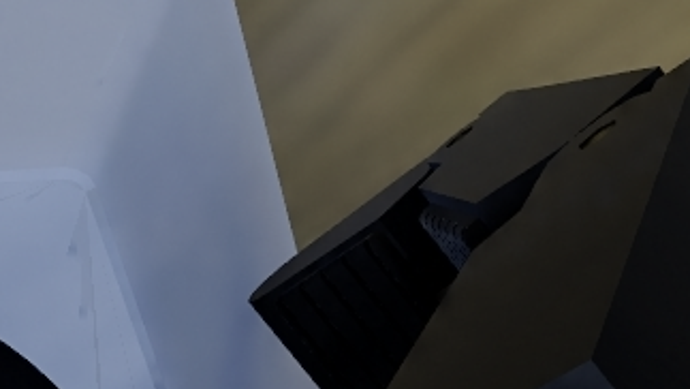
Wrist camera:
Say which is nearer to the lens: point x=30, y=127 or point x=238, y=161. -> point x=30, y=127
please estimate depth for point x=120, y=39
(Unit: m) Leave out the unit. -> 0.155
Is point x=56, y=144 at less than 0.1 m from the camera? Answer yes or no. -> no
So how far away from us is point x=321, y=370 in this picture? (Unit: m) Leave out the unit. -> 0.182
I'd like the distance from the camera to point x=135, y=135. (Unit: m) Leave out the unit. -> 0.151
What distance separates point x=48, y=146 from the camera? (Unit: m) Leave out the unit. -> 0.141
